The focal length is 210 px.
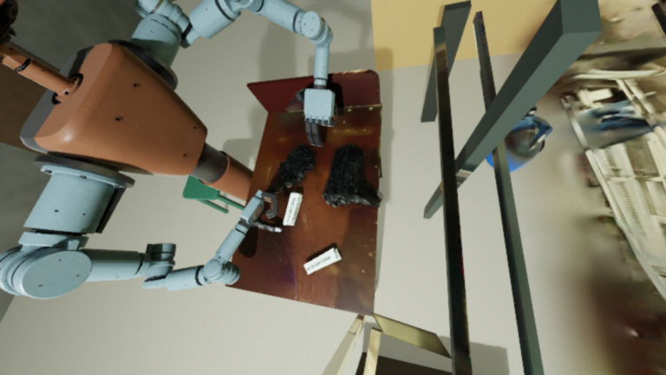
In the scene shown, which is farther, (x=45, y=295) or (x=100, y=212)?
(x=100, y=212)

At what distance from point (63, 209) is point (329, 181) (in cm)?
69.0

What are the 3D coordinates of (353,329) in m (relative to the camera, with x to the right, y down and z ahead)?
(0.053, 0.366, 0.533)

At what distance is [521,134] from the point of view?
1094 mm

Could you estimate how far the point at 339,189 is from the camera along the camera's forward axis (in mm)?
797

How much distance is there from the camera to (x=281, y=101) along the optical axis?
95.8cm

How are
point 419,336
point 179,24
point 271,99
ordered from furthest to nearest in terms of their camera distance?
point 271,99 > point 179,24 > point 419,336

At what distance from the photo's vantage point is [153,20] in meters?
0.626

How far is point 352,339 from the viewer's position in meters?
0.468

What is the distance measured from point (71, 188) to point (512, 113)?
3.096ft

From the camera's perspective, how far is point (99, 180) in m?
0.488

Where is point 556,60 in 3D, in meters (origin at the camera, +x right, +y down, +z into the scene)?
(0.323, -0.184, 0.299)

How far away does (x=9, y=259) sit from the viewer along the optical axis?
40.7cm

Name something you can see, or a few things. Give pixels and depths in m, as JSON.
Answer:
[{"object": "whitish slatted rack", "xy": [660, 286], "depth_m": 0.978}, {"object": "dark grey metal rack", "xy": [576, 36], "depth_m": 0.267}]

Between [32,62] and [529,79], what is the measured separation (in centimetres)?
93.1

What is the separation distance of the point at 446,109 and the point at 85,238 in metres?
1.137

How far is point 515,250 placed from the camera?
0.542 meters

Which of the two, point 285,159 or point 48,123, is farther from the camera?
point 285,159
